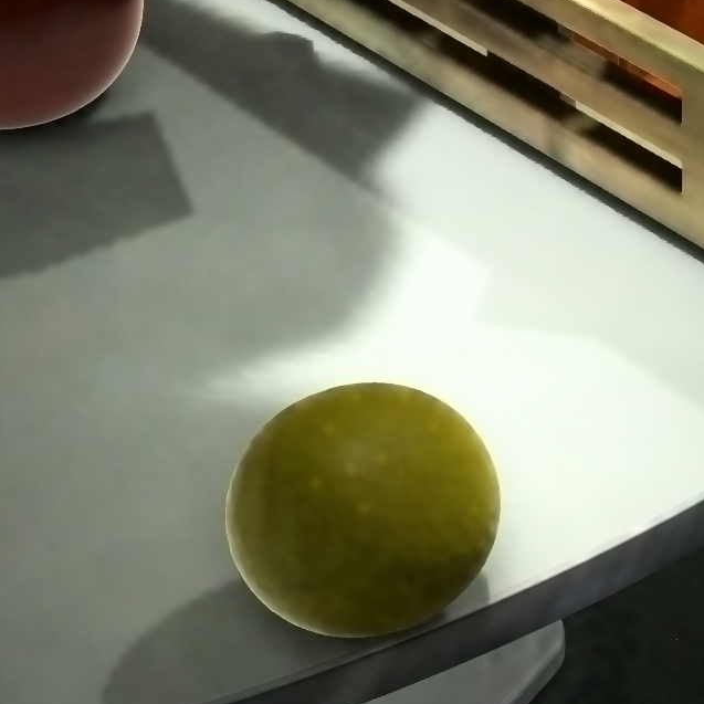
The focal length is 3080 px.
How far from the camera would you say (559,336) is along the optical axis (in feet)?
2.478

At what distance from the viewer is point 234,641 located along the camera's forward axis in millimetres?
671

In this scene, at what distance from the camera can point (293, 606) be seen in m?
0.644

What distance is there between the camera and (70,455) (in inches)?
28.68

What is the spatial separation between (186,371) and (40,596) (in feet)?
0.286

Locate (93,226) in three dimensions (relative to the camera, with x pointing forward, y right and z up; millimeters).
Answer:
(808, -68, 33)

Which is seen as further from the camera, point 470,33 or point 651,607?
point 651,607

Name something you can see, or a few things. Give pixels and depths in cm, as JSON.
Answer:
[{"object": "lemon", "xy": [418, 484], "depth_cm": 63.8}]

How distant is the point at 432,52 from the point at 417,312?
0.105 m

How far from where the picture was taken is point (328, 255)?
790 millimetres

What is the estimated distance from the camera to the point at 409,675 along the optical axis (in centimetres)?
67.4

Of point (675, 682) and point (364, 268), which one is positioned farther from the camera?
point (675, 682)

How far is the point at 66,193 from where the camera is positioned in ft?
2.694

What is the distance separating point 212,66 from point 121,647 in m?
0.246

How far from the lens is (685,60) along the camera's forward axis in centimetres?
75.3

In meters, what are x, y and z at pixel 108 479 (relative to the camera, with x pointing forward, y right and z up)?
(0.720, -0.057, -0.030)

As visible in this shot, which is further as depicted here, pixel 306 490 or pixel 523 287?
pixel 523 287
